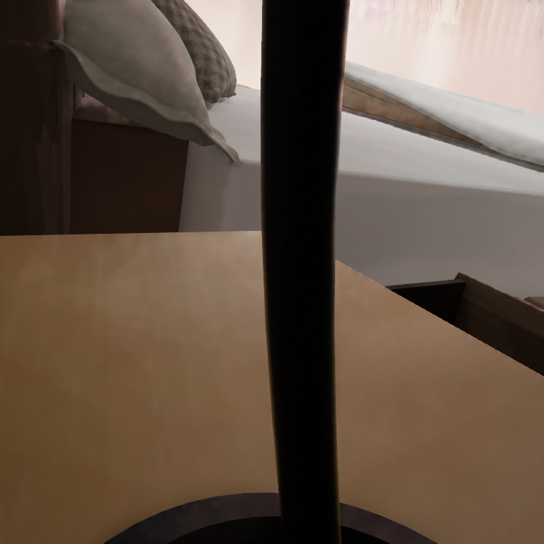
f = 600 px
1. How far is the pillow at pixel (x=142, y=60) from me, looking through this camera?
[A] 36 cm
[B] 25 cm
[C] 80 cm
[D] 54 cm
C
2. Along the viewing direction, how far away is the white blanket at pixel (x=516, y=126)?
[A] 560 cm
[B] 84 cm
[C] 158 cm
[D] 298 cm
C
3. Measure how much further back the point at (x=491, y=288) is relative to the point at (x=292, y=435).
[A] 62 cm
[B] 28 cm
[C] 19 cm
[D] 42 cm
A
